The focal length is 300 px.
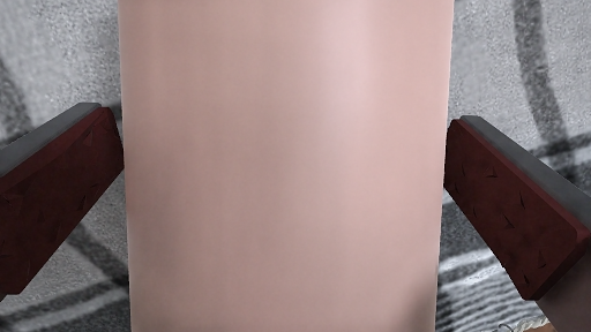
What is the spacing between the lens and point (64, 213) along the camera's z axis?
0.058 metres

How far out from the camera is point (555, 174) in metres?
0.054

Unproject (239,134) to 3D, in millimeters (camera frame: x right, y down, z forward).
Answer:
(-7, -4, 38)

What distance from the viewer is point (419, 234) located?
4.7 cm

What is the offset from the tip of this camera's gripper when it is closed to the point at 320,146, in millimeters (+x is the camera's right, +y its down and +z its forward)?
(6, 4, -41)

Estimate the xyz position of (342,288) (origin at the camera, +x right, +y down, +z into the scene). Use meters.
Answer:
(0.006, 0.017, 0.042)

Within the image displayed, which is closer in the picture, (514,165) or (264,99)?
(264,99)

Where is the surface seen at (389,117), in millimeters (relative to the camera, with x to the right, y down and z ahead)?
(13, -7, 40)

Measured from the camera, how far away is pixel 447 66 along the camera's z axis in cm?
4.9

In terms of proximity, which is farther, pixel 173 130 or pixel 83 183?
pixel 83 183

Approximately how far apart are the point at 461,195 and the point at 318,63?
5.3 centimetres

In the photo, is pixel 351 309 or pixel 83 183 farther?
pixel 83 183

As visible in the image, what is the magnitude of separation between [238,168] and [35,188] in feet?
0.126

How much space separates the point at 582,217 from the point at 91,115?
93 mm

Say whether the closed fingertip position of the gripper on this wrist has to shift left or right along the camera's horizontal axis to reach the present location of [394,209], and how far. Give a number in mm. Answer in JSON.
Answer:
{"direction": "right", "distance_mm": 17}

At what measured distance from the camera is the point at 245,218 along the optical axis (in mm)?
39

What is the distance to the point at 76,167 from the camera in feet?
0.200

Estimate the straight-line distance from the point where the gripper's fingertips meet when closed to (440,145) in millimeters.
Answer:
39

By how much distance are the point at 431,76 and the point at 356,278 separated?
0.102 feet

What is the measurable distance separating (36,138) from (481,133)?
91mm

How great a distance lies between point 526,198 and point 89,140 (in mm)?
85

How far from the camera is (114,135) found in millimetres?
75

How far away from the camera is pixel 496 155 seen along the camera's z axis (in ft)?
0.197

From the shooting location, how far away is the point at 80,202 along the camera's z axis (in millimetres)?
63
